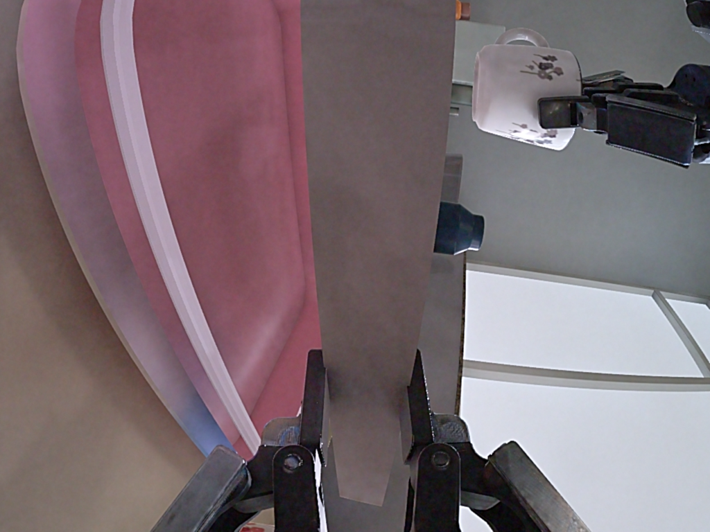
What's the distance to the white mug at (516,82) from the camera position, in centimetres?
It's roughly 19.9 centimetres from the lens.

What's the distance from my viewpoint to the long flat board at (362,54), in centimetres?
That's 5.7 centimetres.

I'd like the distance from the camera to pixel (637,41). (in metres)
The camera is 0.911 metres from pixel (637,41).

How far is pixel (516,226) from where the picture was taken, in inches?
Approximately 57.2 inches.

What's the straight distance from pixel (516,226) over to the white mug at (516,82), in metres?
~1.396 metres

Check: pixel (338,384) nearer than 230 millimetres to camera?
Yes

